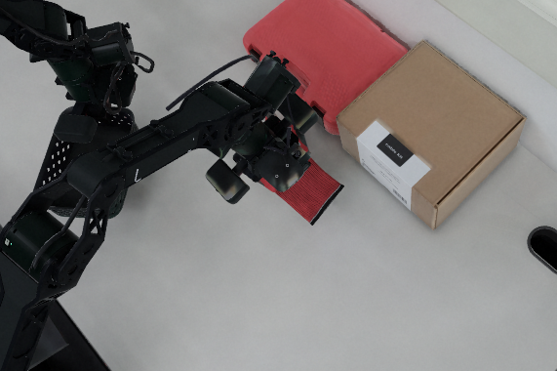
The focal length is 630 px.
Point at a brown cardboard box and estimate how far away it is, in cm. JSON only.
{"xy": [436, 135], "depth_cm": 106.7}
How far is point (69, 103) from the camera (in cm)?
128.8
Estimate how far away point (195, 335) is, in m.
1.074
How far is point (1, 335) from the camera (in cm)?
66.3
